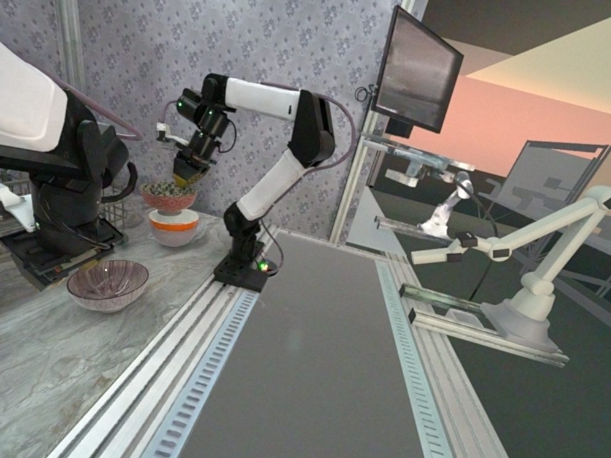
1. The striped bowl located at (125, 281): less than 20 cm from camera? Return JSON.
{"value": false}
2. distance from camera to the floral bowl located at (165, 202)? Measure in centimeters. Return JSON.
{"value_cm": 52.2}
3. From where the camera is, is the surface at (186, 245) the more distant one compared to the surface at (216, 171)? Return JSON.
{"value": false}
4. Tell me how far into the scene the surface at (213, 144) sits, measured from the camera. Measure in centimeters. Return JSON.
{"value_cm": 59.1}
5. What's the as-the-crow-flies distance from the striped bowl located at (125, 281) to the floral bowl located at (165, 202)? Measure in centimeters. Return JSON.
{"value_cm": 17.3}
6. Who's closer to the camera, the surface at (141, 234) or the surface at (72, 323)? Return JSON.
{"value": "surface at (72, 323)"}
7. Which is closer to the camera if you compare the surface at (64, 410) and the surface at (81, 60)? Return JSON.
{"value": "surface at (64, 410)"}
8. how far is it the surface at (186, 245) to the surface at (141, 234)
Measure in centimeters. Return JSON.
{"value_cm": 12.8}
